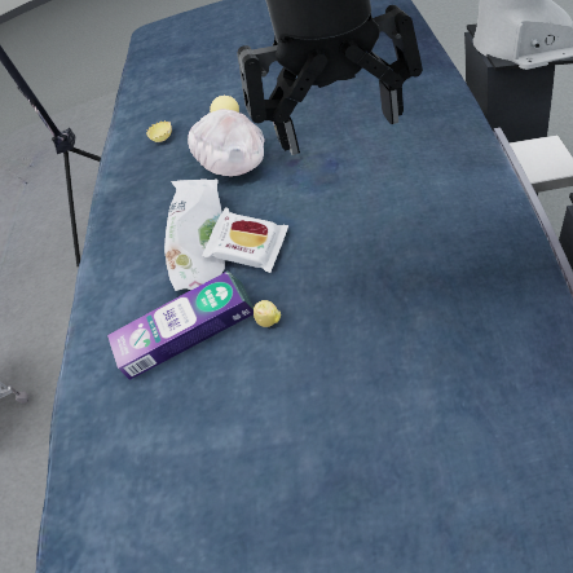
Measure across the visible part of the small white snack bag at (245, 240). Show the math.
Physical size ≈ 9.9 cm
Edge pixels: (212, 231), (279, 250)
Apparent size = sqrt((279 - 212)^2 + (250 - 231)^2) = 70 px
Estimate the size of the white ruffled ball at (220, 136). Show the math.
Physical size ≈ 11.3 cm
Edge pixels: (201, 117), (253, 169)
Apparent size = sqrt((253 - 201)^2 + (169 - 117)^2) = 74 px
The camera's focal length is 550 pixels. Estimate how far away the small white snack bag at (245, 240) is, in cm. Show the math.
Depth = focal length * physical size / apparent size = 550 * 9.9 / 70 = 77.8 cm
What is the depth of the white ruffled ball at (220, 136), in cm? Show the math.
Depth = focal length * physical size / apparent size = 550 * 11.3 / 74 = 84.0 cm
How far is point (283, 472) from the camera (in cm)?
57.9
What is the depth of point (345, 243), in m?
0.721
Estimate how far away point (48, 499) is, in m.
0.638
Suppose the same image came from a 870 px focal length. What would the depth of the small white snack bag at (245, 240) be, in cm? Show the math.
Depth = focal length * physical size / apparent size = 870 * 9.9 / 70 = 123.0 cm
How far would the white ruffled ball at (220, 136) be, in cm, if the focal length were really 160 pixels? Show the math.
Depth = focal length * physical size / apparent size = 160 * 11.3 / 74 = 24.4 cm
